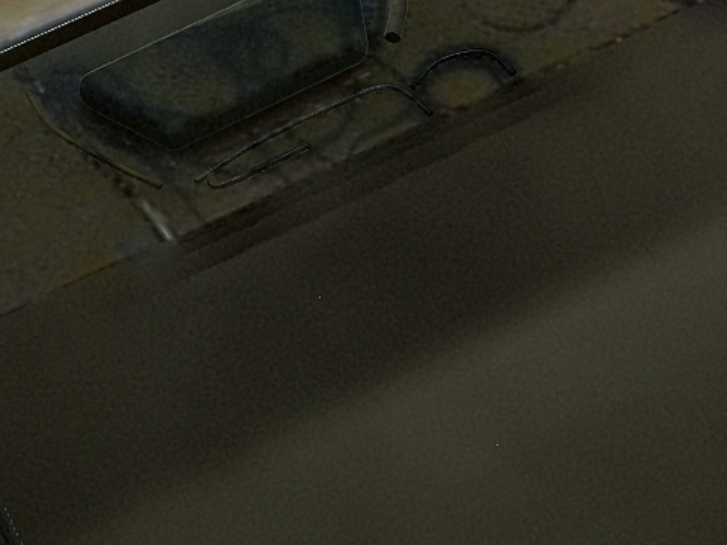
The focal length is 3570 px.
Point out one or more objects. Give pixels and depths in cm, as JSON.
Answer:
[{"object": "dark elongated wedge", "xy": [202, 100], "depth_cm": 438.4}]

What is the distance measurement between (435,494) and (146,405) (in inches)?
14.07

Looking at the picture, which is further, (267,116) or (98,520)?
(267,116)

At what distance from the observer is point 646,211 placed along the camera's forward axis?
4.350 metres

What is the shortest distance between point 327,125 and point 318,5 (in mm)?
164

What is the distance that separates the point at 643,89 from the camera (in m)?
4.472

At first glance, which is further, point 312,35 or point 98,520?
point 312,35

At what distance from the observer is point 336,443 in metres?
4.130

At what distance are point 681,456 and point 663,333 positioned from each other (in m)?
0.179

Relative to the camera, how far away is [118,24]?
452.9 centimetres

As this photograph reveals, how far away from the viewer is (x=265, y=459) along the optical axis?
13.498 feet

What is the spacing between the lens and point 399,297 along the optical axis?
426.3 cm

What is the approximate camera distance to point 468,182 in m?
4.375

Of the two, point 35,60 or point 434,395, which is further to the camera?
point 35,60

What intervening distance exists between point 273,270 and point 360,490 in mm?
336

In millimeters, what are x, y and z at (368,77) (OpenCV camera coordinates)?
(6, -245, 4479)

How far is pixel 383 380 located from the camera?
418.7 cm

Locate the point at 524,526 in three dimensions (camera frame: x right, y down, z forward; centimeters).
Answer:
(18.3, 28.9, 406.2)
